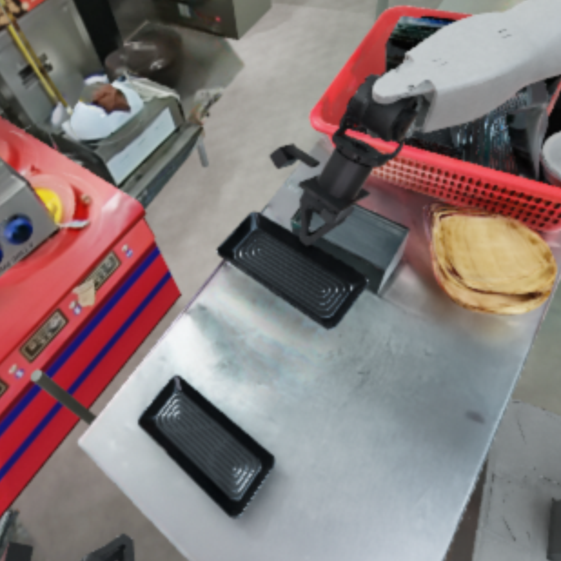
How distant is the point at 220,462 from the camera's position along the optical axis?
718 mm

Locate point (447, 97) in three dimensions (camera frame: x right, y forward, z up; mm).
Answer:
(179, 531, 215)

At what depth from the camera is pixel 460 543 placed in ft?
4.155

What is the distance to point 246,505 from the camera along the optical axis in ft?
2.215

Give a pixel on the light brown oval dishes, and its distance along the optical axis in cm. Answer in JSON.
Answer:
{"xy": [480, 255], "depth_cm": 85.0}

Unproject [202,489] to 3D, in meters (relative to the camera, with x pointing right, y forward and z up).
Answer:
(-0.128, 0.689, -0.296)

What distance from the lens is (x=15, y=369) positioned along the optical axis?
1000mm

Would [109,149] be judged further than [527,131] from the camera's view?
Yes

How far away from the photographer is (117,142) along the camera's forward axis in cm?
160.3

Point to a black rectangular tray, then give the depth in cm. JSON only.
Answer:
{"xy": [327, 287], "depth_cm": 68.0}

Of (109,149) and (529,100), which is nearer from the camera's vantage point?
(529,100)

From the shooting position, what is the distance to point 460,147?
79.6cm

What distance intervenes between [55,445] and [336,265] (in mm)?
1133

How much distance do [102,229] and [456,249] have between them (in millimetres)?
749

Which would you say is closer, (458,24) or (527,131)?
(458,24)

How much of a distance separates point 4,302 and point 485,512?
3.830ft

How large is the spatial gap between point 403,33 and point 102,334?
107.6cm

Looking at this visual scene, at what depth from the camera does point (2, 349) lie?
0.889 metres

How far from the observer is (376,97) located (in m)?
0.528
